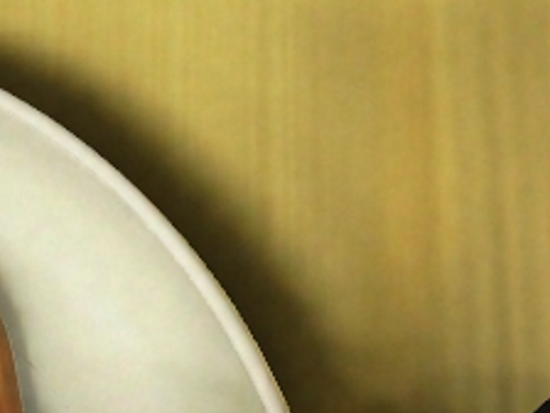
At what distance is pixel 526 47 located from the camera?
14.9 cm

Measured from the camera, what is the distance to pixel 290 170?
6.01 inches

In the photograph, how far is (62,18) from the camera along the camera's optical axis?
16.5 centimetres

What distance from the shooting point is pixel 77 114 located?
161mm

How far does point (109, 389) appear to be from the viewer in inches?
5.84

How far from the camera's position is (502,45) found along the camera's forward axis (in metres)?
0.15

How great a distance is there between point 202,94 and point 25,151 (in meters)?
0.04

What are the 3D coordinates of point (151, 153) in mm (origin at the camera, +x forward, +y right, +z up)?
(158, -25, 10)

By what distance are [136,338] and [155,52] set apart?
0.189 ft

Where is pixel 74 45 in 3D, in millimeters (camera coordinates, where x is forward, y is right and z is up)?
(163, -42, 33)

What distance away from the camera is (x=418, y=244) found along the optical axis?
0.15 metres

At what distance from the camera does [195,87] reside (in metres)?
0.16

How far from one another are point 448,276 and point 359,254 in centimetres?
1.7

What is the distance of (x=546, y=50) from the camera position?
14.8cm

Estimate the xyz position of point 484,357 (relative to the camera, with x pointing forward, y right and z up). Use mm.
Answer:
(142, 38, -27)

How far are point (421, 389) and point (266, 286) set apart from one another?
0.03 metres
